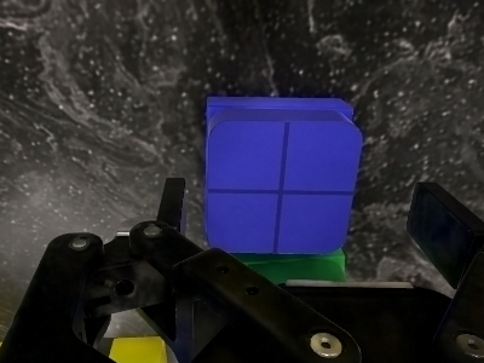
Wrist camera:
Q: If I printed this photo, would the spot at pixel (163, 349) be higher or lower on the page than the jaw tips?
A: lower
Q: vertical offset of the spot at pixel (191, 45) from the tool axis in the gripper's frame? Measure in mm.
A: up: 53 millimetres
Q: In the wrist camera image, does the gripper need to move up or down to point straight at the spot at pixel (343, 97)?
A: up
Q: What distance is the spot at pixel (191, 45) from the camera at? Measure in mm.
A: 184 millimetres
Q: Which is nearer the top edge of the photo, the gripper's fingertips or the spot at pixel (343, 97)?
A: the spot at pixel (343, 97)
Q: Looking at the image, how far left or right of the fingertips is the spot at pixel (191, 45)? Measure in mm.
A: left: 42 millimetres
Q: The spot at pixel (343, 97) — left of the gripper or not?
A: no
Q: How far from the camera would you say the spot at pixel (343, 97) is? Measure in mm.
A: 192 millimetres
